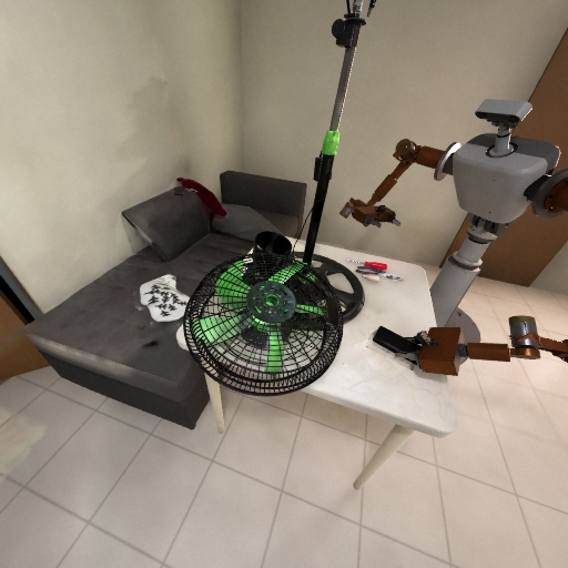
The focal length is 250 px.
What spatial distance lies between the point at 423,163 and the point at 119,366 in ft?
5.457

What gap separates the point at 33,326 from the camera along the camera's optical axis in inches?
46.00

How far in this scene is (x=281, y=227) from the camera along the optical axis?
7.161 ft

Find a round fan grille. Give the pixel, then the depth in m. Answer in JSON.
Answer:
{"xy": [273, 311], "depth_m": 0.746}

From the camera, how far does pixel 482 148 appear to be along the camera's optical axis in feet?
3.253

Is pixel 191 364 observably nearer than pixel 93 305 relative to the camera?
Yes

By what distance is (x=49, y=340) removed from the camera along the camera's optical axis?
1.121 meters

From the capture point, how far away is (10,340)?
1.331m

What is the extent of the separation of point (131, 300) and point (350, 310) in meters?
1.135

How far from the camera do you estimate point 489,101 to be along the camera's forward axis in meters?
0.851

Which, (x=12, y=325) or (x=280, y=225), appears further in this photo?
(x=280, y=225)

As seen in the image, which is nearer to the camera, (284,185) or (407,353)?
(407,353)

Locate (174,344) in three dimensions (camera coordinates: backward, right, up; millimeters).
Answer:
(-1135, -492, -272)

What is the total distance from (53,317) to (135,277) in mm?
415

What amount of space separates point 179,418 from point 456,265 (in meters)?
1.595

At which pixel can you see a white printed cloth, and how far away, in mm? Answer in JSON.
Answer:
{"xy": [161, 298], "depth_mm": 1280}

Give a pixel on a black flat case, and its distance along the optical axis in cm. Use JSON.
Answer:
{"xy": [389, 338], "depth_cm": 79.5}

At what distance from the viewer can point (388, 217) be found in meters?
1.098

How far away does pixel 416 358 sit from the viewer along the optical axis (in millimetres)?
707

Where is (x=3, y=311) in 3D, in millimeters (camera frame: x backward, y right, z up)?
(-1237, -1376, -133)
